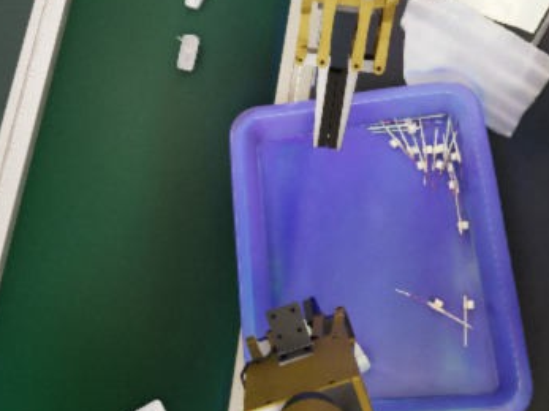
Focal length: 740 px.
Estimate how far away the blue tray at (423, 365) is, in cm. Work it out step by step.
True size ≈ 26.6 cm
Opposite edges: (238, 284), (507, 246)
Size in pixels = √((507 − 238)² + (284 − 246)²) = 272 px
Depth = focal length × true size ÷ size in pixels = 740 × 26.6 ÷ 272 = 72.4 cm
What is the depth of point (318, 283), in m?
0.774
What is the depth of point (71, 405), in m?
0.803
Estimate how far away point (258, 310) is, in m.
0.757
